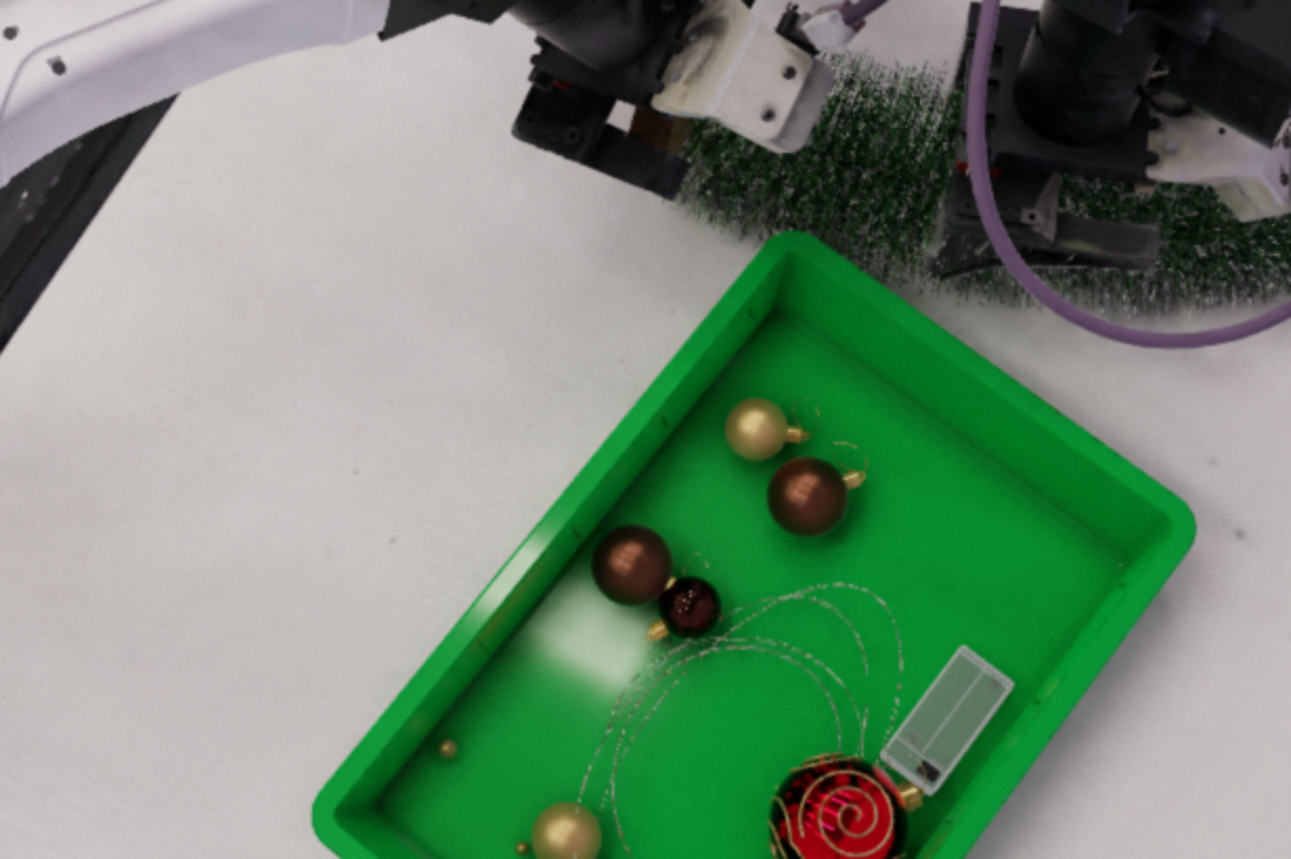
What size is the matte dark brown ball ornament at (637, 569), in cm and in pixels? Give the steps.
Real size ≈ 4.0 cm
Edge pixels: (603, 536), (662, 594)
Apparent size = √((662 − 603)² + (594 − 536)²) = 83 px
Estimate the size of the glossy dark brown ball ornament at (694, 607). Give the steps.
Real size ≈ 3.1 cm
Edge pixels: (658, 609), (722, 606)
Apparent size = √((722 − 658)² + (609 − 606)²) = 64 px
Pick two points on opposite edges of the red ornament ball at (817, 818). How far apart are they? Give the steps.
Real size ≈ 6.5 cm
Edge pixels: (769, 802), (907, 848)
Apparent size = √((907 − 769)² + (848 − 802)²) = 145 px
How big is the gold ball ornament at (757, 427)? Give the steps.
Real size ≈ 3.0 cm
Edge pixels: (729, 442), (783, 415)
Apparent size = √((783 − 729)² + (442 − 415)²) = 60 px
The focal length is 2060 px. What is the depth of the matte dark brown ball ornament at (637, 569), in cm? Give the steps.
Depth = focal length × real size ÷ apparent size = 2060 × 4.0 ÷ 83 = 99.3 cm
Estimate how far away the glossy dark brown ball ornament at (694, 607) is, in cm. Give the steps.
Depth = focal length × real size ÷ apparent size = 2060 × 3.1 ÷ 64 = 99.8 cm
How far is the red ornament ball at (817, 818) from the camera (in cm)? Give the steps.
Depth = focal length × real size ÷ apparent size = 2060 × 6.5 ÷ 145 = 92.3 cm
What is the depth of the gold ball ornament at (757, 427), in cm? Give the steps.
Depth = focal length × real size ÷ apparent size = 2060 × 3.0 ÷ 60 = 103.0 cm
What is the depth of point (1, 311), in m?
1.084
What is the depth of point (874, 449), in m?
1.031
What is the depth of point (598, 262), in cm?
107.5
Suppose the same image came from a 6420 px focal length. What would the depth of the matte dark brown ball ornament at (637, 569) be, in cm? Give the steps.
Depth = focal length × real size ÷ apparent size = 6420 × 4.0 ÷ 83 = 309.4 cm
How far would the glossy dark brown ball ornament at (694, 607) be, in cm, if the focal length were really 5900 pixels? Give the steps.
Depth = focal length × real size ÷ apparent size = 5900 × 3.1 ÷ 64 = 285.8 cm
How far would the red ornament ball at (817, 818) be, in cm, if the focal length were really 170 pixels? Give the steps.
Depth = focal length × real size ÷ apparent size = 170 × 6.5 ÷ 145 = 7.6 cm
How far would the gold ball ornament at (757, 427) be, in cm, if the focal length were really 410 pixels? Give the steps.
Depth = focal length × real size ÷ apparent size = 410 × 3.0 ÷ 60 = 20.5 cm
